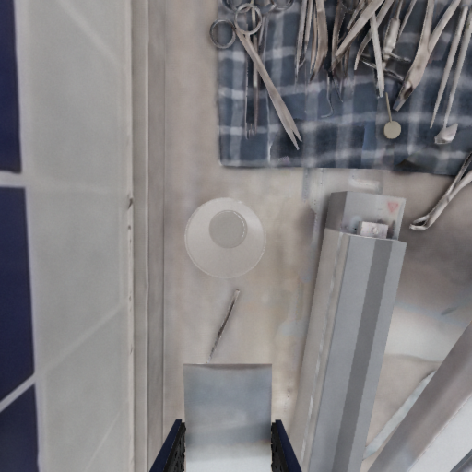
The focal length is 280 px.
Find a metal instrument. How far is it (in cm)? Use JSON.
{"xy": [444, 136], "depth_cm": 30.4}
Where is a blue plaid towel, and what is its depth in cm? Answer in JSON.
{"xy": [351, 142], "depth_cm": 31.0}
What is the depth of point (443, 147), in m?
0.310
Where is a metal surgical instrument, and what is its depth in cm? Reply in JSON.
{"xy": [428, 42], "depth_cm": 29.0}
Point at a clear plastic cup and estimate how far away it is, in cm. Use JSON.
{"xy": [225, 250], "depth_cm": 31.6}
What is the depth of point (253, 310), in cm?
33.7
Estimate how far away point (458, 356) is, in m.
0.122
